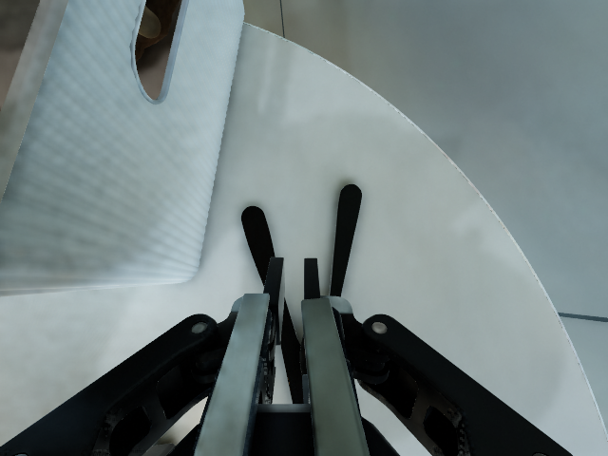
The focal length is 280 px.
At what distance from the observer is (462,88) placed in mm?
444

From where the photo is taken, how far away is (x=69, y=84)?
0.085 m

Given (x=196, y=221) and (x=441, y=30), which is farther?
(x=441, y=30)

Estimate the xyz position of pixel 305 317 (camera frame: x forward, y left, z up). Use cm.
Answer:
(8.8, 0.0, -2.9)

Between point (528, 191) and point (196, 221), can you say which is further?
point (528, 191)

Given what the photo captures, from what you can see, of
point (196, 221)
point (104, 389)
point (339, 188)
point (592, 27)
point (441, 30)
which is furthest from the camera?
point (441, 30)

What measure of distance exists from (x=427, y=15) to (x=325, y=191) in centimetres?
38.3

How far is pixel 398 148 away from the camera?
0.782 ft

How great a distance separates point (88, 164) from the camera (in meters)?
0.097

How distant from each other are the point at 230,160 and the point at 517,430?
0.764ft

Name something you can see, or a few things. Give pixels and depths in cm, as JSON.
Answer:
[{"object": "black plastic spoon", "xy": [348, 203], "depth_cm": 22.3}, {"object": "black plastic knife", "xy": [262, 257], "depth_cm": 21.5}]

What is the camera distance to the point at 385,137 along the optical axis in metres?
0.241

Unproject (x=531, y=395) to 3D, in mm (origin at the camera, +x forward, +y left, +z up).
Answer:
(198, -163, -120)

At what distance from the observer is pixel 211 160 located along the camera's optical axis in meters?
0.222

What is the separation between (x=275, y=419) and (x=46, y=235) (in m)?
0.086

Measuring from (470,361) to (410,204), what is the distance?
0.125 m

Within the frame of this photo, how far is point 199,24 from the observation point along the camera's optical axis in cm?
17.3

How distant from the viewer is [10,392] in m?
0.202
